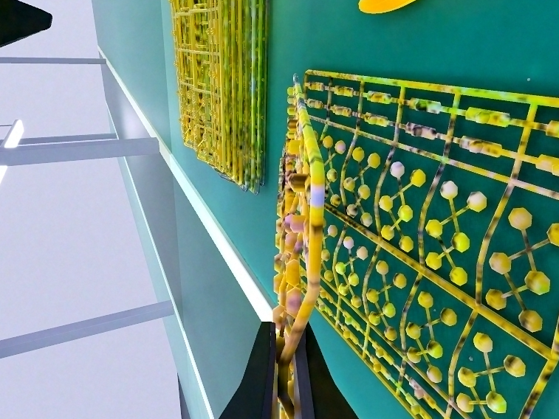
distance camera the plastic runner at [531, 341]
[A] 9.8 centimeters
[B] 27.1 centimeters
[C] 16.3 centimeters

[C] 16.3 centimeters

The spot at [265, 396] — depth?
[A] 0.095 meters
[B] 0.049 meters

[A] 0.095 meters

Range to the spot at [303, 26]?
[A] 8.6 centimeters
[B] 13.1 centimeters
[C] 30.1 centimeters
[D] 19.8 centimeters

[C] 30.1 centimeters

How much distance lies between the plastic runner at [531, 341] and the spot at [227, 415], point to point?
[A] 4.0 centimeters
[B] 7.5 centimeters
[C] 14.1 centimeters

[C] 14.1 centimeters

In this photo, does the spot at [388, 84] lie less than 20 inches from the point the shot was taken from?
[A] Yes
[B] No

[A] Yes

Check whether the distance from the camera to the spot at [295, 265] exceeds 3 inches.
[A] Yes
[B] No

[A] Yes

